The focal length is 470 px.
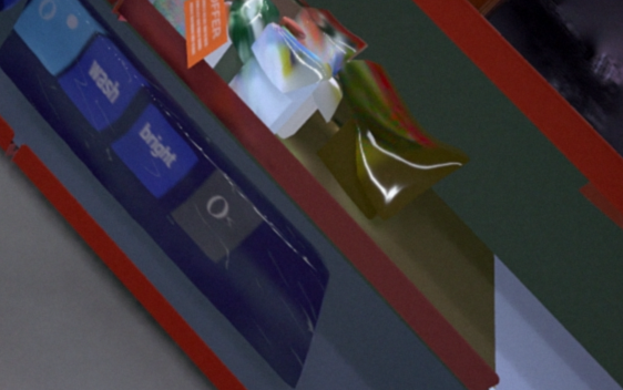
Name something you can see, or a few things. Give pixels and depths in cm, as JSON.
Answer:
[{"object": "blue detergent packs", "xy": [196, 222], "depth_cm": 84.1}, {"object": "shiny yellow pack", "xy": [366, 150], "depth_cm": 83.3}, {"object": "orange offer card", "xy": [201, 8], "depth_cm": 72.0}]

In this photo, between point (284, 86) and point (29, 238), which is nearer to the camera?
point (284, 86)

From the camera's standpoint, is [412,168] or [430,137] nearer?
[412,168]

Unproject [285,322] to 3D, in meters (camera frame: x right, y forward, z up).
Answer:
(-0.045, 0.824, -0.223)

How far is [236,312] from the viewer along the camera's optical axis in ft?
2.697

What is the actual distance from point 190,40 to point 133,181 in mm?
277

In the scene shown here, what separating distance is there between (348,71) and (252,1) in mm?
206

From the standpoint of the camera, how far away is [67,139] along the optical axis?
84.7 centimetres

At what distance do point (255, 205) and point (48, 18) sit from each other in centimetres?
50.8

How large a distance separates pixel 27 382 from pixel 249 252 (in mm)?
380

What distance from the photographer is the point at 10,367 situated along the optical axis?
2.262 ft

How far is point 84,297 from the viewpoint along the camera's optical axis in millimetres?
839

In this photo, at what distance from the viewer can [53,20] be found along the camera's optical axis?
33.54 inches

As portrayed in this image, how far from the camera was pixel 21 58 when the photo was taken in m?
0.853

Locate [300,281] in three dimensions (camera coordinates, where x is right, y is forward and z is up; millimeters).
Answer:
(-19, 833, -154)

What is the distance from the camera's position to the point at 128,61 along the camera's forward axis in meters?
0.863

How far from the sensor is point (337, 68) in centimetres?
83.0

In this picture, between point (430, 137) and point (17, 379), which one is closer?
point (17, 379)
